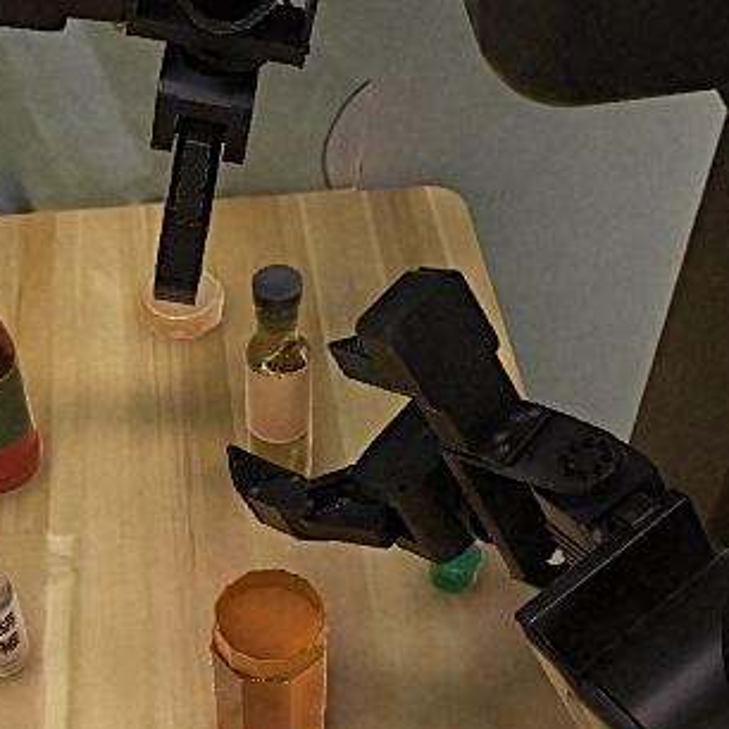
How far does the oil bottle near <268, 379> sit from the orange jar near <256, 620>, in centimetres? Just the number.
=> 17.2
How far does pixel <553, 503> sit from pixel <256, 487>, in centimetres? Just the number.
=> 20.0
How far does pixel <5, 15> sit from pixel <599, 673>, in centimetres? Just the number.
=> 45.3
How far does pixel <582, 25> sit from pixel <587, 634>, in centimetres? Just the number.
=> 24.1
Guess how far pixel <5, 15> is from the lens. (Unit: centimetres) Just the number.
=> 67.9
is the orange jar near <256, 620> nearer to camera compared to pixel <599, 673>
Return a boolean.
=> False
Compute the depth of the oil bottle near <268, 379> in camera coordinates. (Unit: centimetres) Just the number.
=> 83.7
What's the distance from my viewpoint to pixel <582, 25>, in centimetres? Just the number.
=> 49.0
